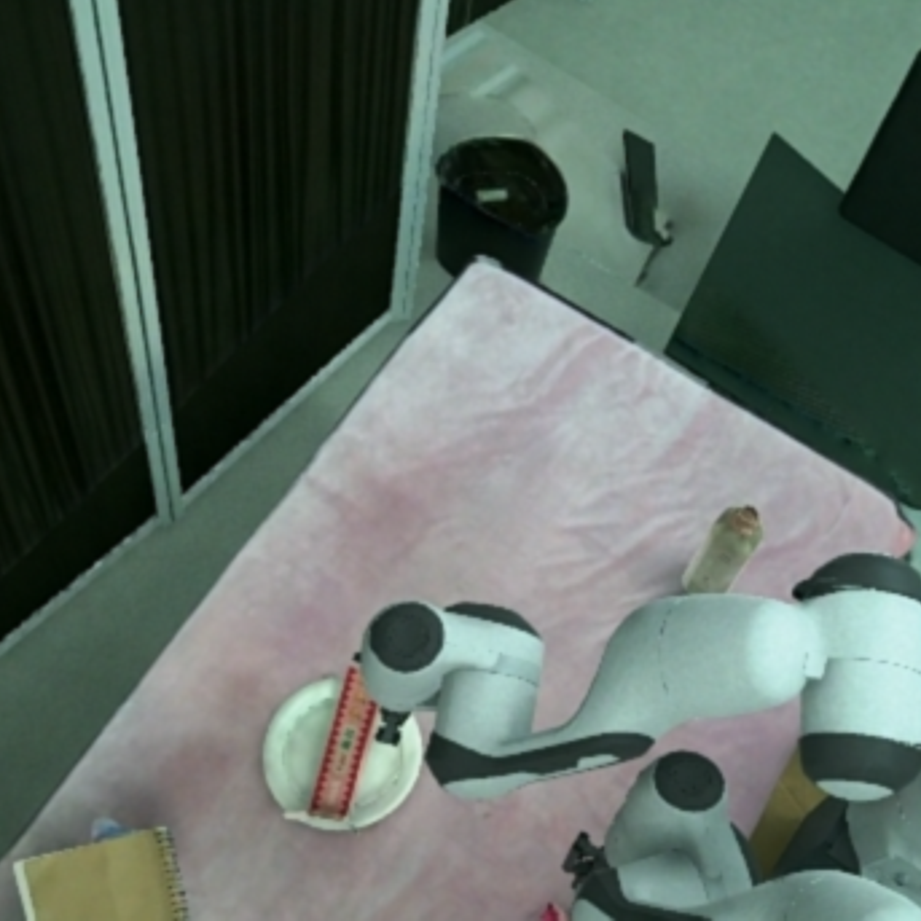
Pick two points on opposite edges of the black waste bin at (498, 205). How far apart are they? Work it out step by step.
Real size: about 24.4 cm
Opposite edges: (437, 208), (569, 208)
Apparent size = 569 - 437 = 132 px
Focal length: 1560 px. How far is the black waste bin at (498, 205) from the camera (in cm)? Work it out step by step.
Distance from the camera = focal length * real size / apparent size = 1560 * 24.4 / 132 = 288.4 cm
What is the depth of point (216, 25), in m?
1.793
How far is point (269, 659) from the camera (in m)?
1.848
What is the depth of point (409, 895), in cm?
175.8
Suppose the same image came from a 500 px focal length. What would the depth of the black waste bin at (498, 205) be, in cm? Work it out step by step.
Distance from the camera = focal length * real size / apparent size = 500 * 24.4 / 132 = 92.4 cm
